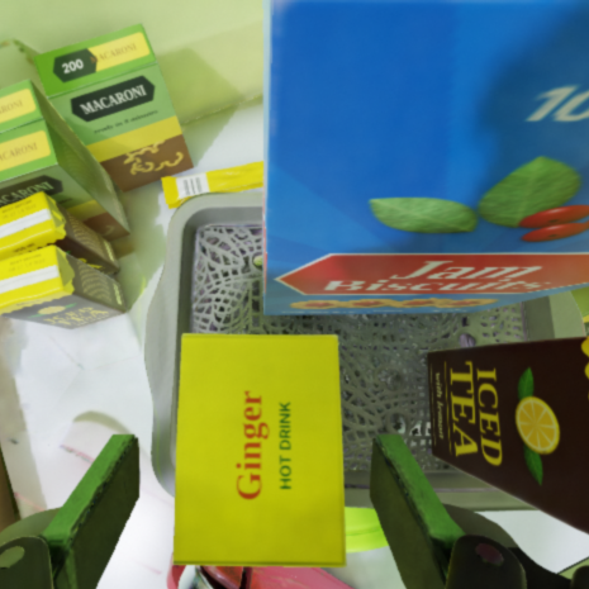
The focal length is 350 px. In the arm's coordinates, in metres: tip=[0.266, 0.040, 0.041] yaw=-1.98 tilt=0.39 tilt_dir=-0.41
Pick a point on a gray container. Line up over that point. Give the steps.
Gray container: pixel (169, 329)
Spot straight below the gripper: (258, 412)
Offset right in the image: about -0.054 m
Offset up in the image: about 0.049 m
Image right, in the arm's axes = (cos(yaw), sin(yaw)) = (cos(-1.98), sin(-1.98)) = (-0.398, -0.917)
Image up, in the arm's axes = (-sin(yaw), cos(yaw)) = (0.917, -0.398)
Move = offset right * image right + offset up * image up = -0.054 * (-0.398, -0.917) + 0.049 * (0.917, -0.398) = (0.066, 0.030) m
Target = tip + move = (0.266, 0.040) + (0.066, 0.030) = (0.332, 0.070) m
Length of the move = sqrt(0.066^2 + 0.030^2) = 0.072 m
Lined up before moving (within 0.02 m)? 0.072 >= 0.02, so no
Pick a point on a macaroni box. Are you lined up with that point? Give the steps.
Macaroni box: pixel (127, 115)
Spot straight below the gripper: (258, 412)
Offset right in the image: about -0.117 m
Offset up in the image: about 0.244 m
Image right, in the arm's axes = (cos(yaw), sin(yaw)) = (cos(-1.98), sin(-1.98)) = (-0.398, -0.917)
Image up, in the arm's axes = (-sin(yaw), cos(yaw)) = (0.917, -0.398)
Move = offset right * image right + offset up * image up = -0.117 * (-0.398, -0.917) + 0.244 * (0.917, -0.398) = (0.270, 0.010) m
Target = tip + move = (0.266, 0.040) + (0.270, 0.010) = (0.536, 0.050) m
Length of the move = sqrt(0.270^2 + 0.010^2) = 0.270 m
Lined up (within 0.02 m)? 0.270 >= 0.02, so no
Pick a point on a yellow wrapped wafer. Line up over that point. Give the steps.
Yellow wrapped wafer: pixel (248, 174)
Spot straight below the gripper: (258, 412)
Offset right in the image: about -0.013 m
Offset up in the image: about 0.236 m
Image right, in the arm's axes = (cos(yaw), sin(yaw)) = (cos(-1.98), sin(-1.98)) = (-0.398, -0.917)
Image up, in the arm's axes = (-sin(yaw), cos(yaw)) = (0.917, -0.398)
Move = offset right * image right + offset up * image up = -0.013 * (-0.398, -0.917) + 0.236 * (0.917, -0.398) = (0.222, -0.082) m
Target = tip + move = (0.266, 0.040) + (0.222, -0.082) = (0.488, -0.042) m
Length of the move = sqrt(0.222^2 + (-0.082)^2) = 0.237 m
Lined up before moving (within 0.02 m)? 0.237 >= 0.02, so no
